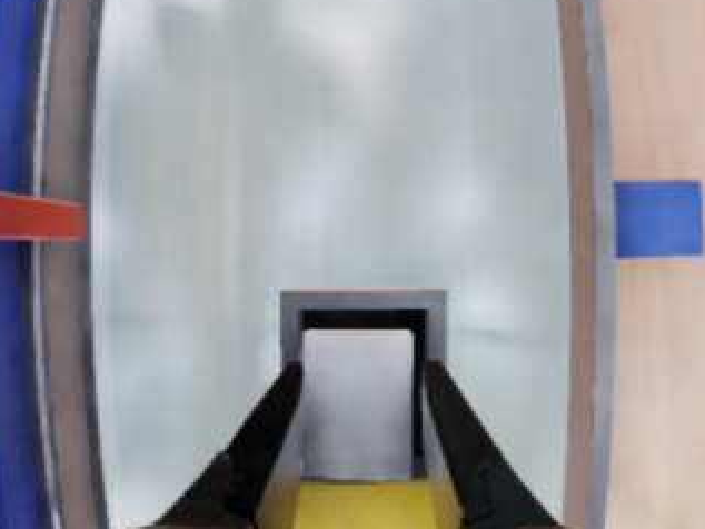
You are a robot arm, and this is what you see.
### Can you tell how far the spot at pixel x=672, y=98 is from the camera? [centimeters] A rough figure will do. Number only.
21

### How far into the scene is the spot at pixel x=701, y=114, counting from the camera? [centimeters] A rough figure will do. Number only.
21

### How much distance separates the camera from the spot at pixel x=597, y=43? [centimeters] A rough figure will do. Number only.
16

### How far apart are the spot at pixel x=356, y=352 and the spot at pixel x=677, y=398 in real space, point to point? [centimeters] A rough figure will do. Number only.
14

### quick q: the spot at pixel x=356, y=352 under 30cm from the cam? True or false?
true

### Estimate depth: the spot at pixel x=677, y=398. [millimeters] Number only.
209

